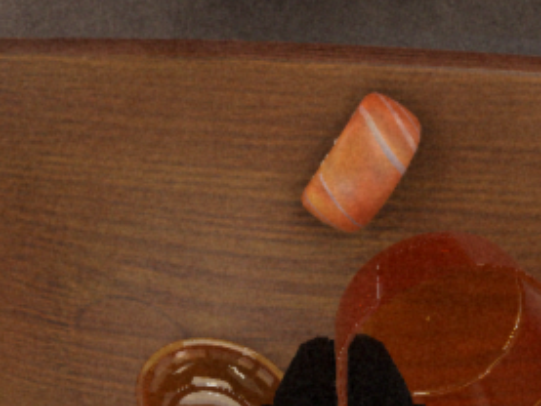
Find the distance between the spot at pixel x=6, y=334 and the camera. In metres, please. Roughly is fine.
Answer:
about 0.28 metres
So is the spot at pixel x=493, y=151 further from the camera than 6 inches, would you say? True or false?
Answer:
true
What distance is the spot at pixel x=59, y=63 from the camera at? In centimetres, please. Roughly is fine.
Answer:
about 24 centimetres
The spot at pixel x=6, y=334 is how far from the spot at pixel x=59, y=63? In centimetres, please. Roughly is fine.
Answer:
about 16 centimetres
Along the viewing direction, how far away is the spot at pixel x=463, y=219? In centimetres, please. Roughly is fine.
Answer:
about 23 centimetres
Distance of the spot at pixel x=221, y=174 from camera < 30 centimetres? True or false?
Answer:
true
